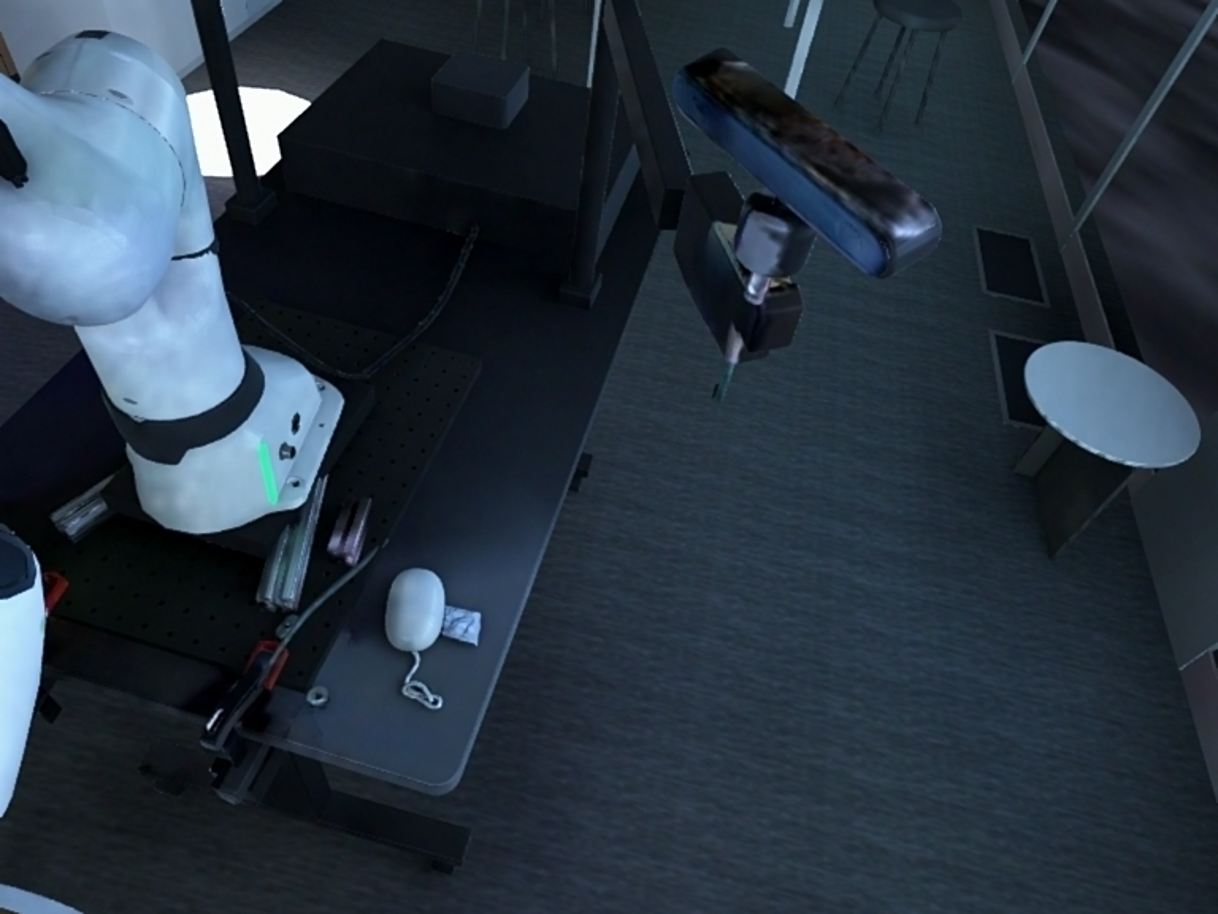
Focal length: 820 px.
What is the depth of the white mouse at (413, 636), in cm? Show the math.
Actual size ≈ 12.5 cm
Opposite edges: (413, 697), (415, 568)
Size in the image = sqrt((415 - 413)^2 + (697 - 568)^2) = 129 px
Distance = focal length * actual size / size in the image = 820 * 12.5 / 129 = 79.5 cm
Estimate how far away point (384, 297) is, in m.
1.097
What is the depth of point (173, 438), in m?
0.685
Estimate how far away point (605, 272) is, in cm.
118.9
